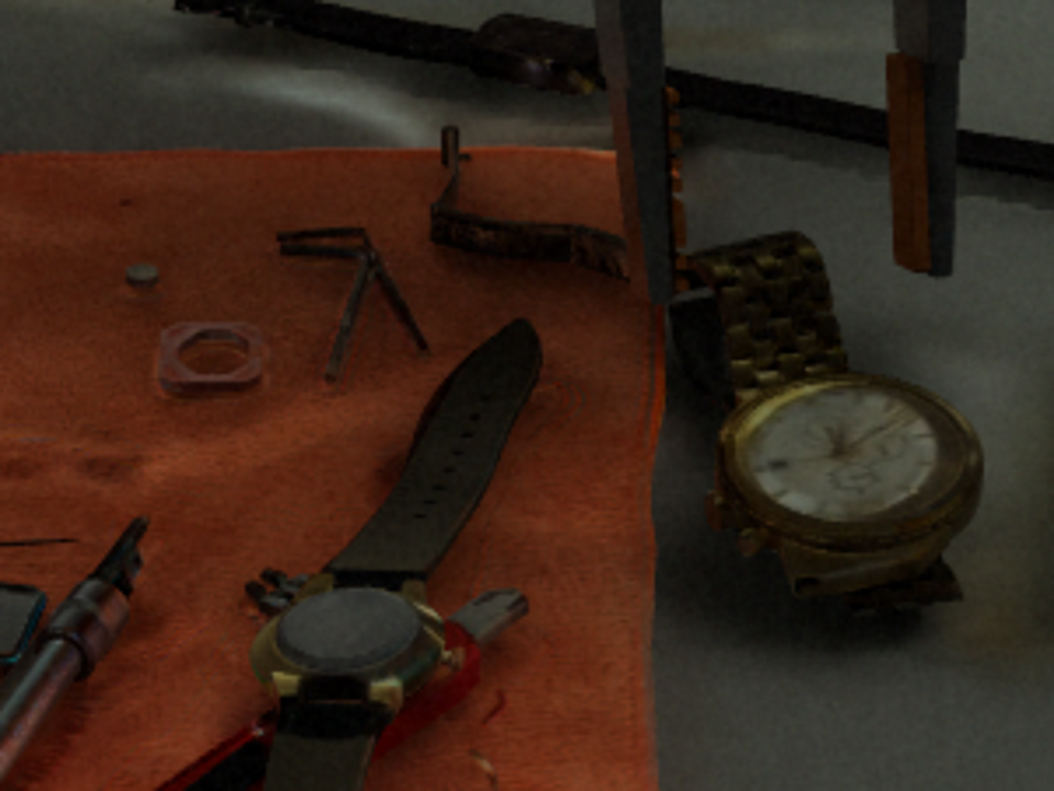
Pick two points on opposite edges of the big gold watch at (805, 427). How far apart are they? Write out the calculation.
Physical size ≈ 4.2 cm
Edge pixels: (714, 445), (944, 402)
Size in the image = √((944 − 714)² + (445 − 402)²) = 234 px
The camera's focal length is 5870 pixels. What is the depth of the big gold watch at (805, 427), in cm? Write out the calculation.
Depth = focal length × physical size ÷ size in the image = 5870 × 4.2 ÷ 234 = 105.4 cm
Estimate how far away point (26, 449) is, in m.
1.080
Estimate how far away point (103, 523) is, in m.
1.058
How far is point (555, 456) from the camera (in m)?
1.067
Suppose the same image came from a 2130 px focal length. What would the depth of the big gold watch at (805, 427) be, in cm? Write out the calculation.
Depth = focal length × physical size ÷ size in the image = 2130 × 4.2 ÷ 234 = 38.2 cm
